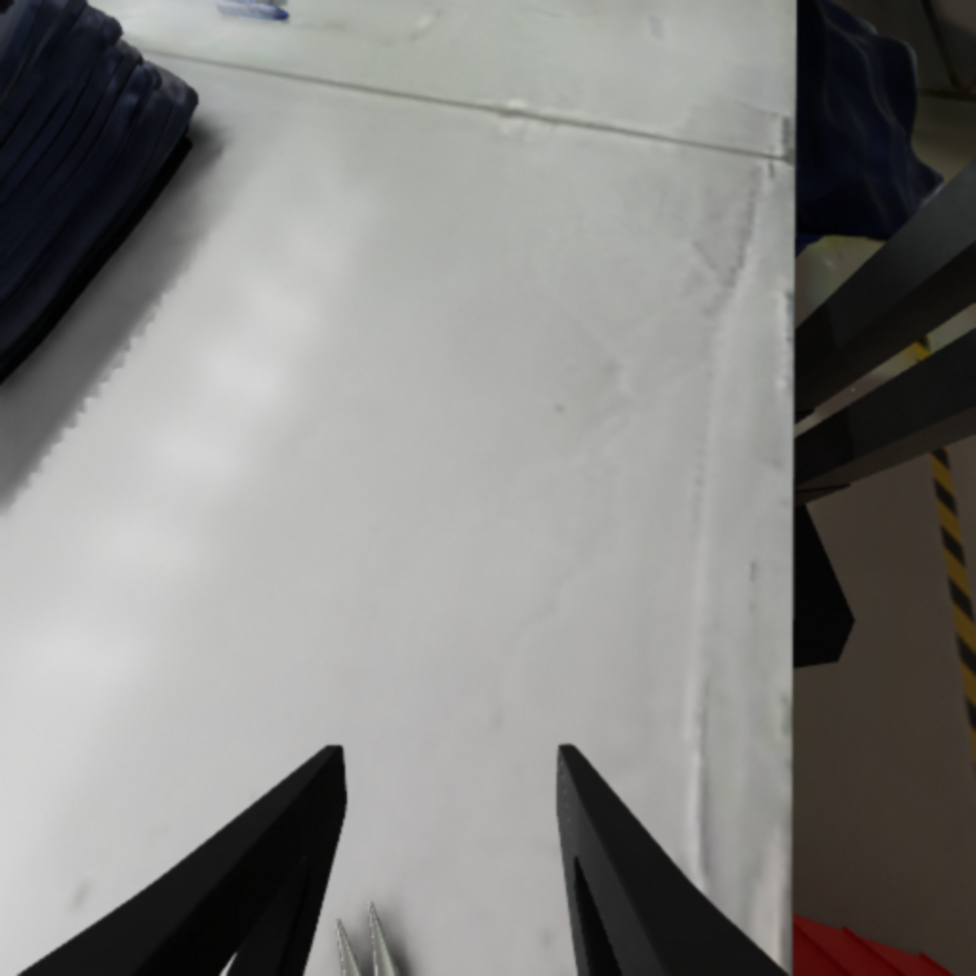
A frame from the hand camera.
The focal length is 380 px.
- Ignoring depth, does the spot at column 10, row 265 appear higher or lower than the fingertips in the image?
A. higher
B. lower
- A
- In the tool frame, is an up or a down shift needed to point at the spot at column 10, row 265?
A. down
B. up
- B
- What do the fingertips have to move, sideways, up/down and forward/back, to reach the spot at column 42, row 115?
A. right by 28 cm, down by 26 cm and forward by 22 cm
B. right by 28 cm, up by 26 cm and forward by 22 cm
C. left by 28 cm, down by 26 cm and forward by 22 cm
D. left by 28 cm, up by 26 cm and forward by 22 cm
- D
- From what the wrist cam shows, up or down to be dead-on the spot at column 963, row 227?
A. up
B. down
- A
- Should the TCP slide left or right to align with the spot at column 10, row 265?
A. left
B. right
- A
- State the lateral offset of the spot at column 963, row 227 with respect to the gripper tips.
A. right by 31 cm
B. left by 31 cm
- A
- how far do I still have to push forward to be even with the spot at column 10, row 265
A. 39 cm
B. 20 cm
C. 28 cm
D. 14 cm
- B
